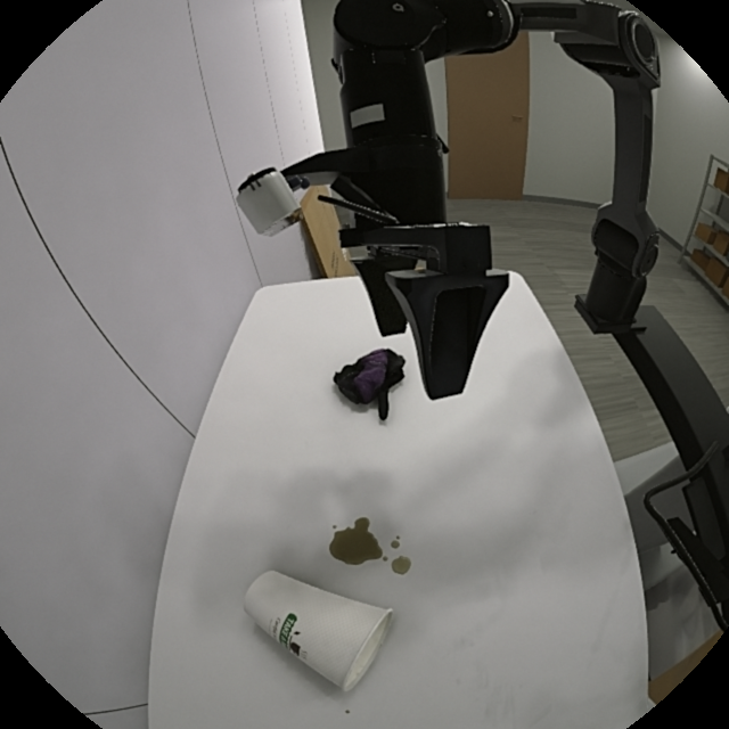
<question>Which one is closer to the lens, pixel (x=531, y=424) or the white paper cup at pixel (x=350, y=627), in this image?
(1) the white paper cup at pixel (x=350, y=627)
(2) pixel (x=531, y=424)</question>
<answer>1</answer>
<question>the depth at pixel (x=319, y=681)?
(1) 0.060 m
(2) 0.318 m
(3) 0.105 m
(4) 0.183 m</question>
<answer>4</answer>
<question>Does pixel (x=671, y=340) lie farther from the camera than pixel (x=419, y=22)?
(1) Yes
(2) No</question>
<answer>1</answer>
